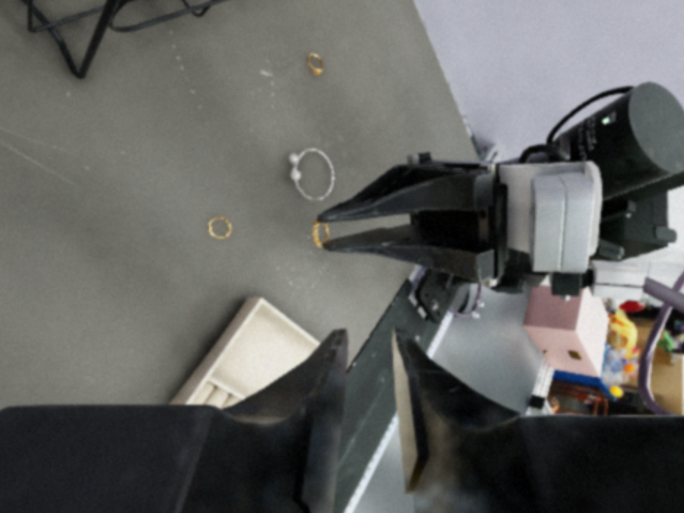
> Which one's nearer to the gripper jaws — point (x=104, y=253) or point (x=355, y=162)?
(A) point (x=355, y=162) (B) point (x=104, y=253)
B
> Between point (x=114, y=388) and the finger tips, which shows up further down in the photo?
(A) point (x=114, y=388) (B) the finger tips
A
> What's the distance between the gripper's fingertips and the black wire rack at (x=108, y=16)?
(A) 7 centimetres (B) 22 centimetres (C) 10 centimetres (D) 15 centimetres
B
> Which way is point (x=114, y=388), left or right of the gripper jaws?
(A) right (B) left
B
